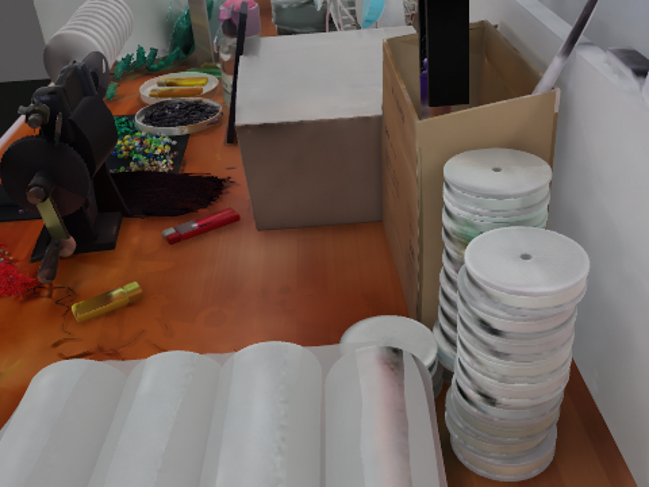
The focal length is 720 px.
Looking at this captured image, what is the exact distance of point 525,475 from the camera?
1.419 feet

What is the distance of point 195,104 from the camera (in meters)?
1.02

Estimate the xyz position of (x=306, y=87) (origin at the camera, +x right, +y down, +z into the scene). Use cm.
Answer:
(-1.9, -16.0, 73.8)

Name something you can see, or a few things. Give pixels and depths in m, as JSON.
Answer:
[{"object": "box", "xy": [322, 135], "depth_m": 0.668}, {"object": "red lighter", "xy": [177, 232], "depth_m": 0.713}]

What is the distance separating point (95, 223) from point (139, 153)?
0.584ft

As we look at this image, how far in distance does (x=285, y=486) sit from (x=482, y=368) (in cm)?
12.6

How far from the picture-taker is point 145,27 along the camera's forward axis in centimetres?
127.7

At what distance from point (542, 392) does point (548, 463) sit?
69 mm

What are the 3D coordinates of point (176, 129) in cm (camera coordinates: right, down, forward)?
(-19.2, -14.9, 94.0)

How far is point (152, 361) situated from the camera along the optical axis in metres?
0.45

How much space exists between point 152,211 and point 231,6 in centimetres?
33.5

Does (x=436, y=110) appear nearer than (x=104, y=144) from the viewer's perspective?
Yes

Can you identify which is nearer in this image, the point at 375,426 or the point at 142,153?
the point at 375,426

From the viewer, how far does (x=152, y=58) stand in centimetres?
119.5

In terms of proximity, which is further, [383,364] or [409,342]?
[409,342]

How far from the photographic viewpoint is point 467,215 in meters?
0.43

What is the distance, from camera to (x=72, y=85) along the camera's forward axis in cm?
64.7

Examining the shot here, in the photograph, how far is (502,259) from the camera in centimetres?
38.5
